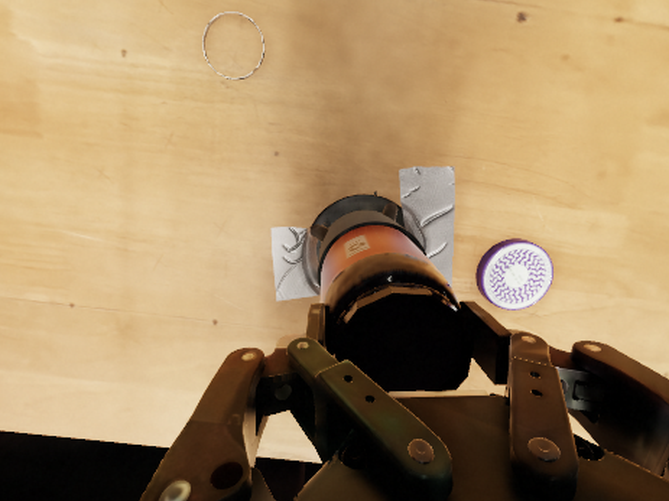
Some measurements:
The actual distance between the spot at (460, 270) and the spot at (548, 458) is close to 24.2 cm.
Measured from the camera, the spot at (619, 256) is 29.4 cm away.
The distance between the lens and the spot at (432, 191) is 27.5 cm.
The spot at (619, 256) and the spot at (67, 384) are 54.7 cm apart.
